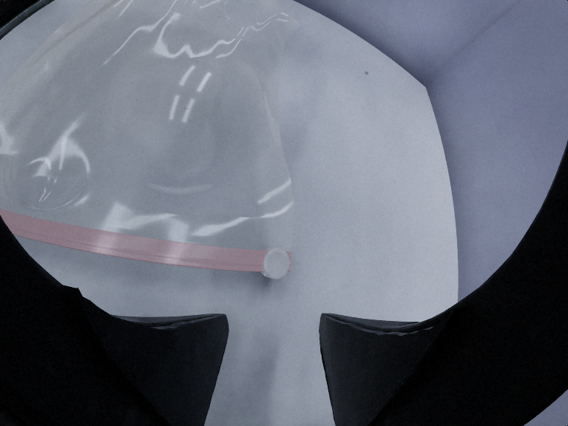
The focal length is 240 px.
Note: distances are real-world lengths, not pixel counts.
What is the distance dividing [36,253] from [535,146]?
52.5cm

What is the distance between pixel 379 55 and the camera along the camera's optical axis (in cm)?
39.5

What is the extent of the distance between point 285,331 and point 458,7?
628 mm

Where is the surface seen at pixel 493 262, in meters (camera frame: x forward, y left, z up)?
(0.229, -0.270, -0.063)

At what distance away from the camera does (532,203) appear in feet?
0.634

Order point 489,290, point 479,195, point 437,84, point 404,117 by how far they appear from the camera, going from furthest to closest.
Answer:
point 437,84
point 404,117
point 479,195
point 489,290

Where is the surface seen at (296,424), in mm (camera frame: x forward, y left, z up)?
(129, -9, -152)

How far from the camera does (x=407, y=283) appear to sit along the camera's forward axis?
0.214 meters

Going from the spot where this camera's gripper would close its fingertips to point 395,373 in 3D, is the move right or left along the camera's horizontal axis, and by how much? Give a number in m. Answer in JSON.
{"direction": "right", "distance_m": 0.024}

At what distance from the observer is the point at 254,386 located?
13.0 cm

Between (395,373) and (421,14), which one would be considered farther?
(421,14)

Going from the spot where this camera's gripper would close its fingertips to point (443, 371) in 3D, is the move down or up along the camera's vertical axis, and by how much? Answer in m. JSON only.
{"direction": "up", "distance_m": 0.021}

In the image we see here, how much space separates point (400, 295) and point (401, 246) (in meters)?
0.050

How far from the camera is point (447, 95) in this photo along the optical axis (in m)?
0.395

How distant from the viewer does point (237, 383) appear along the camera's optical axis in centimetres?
12.7

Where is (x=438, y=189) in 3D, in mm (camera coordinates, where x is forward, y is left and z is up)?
(299, -219, 33)

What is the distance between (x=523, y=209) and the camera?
204mm

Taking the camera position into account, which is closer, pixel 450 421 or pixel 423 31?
pixel 450 421

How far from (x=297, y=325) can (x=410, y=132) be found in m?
0.313

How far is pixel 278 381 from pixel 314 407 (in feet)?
0.127

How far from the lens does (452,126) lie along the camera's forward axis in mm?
366

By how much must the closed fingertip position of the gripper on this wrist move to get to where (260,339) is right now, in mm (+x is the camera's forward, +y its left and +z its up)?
(42, 10, -40)

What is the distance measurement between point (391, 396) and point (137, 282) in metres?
0.143

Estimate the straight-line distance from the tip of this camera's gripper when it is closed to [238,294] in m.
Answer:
0.054

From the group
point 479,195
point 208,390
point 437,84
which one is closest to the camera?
point 208,390

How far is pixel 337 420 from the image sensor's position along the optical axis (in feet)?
0.198

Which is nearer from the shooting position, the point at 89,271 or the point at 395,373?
the point at 395,373
